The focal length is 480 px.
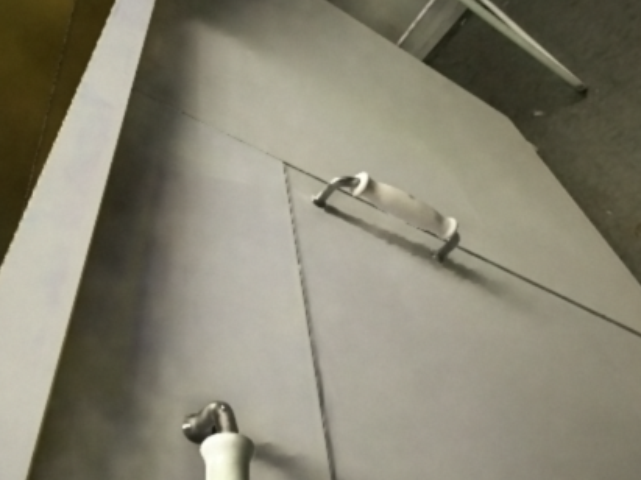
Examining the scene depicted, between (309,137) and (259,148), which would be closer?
(259,148)

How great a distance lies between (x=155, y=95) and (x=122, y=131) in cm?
6.7

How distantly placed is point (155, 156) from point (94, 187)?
8.6 cm

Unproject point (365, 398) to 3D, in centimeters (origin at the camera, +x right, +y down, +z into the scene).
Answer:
(2.3, 8.6, 26.4)

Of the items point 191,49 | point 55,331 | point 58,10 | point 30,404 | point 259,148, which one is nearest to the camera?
point 30,404

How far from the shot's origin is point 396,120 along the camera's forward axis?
25.67 inches

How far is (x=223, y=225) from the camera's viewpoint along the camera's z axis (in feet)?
0.94

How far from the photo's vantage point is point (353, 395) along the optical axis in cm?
25.9

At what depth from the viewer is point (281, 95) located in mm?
483

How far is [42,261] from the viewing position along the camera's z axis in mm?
165

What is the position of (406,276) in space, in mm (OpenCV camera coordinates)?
(61, 29, 387)

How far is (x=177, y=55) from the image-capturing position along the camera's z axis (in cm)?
40.6

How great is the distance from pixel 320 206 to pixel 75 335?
22.9cm

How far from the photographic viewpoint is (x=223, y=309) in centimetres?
23.8

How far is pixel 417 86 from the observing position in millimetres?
849

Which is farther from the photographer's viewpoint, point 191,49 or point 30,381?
point 191,49

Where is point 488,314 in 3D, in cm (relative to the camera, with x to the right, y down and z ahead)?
(13.4, 6.3, 43.1)

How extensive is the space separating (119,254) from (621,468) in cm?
38.9

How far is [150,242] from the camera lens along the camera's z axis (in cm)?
23.7

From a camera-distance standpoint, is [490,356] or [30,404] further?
[490,356]

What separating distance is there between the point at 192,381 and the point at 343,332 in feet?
0.38

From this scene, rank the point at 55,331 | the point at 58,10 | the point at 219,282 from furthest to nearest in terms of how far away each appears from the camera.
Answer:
the point at 58,10
the point at 219,282
the point at 55,331

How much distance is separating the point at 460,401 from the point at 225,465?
0.21 metres
